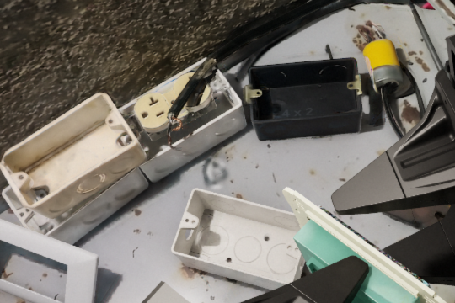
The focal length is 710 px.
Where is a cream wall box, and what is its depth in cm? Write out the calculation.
Position in the image: (53, 176)
Edges: (15, 194), (127, 123)
Apparent size = √((127 - 15)² + (194 - 123)²) = 133 px
Actual size ≈ 10.4 cm
Distance from the camera = focal length × actual size / apparent size = 710 × 10.4 / 133 = 55.5 cm
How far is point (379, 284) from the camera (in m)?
0.34
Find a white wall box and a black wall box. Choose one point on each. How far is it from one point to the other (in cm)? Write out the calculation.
White wall box: at (211, 239), depth ≈ 62.8 cm
Black wall box: at (333, 107), depth ≈ 66.6 cm
Difference in the image plane ≈ 16.5 cm
Depth difference = 66.6 - 62.8 = 3.8 cm
Distance = √(difference in the image plane² + depth difference²) = √(16.5² + 3.8²) = 16.9 cm
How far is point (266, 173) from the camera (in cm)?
65.1
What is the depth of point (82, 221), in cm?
61.5
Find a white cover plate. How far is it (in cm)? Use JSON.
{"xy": [84, 273], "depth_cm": 58.4}
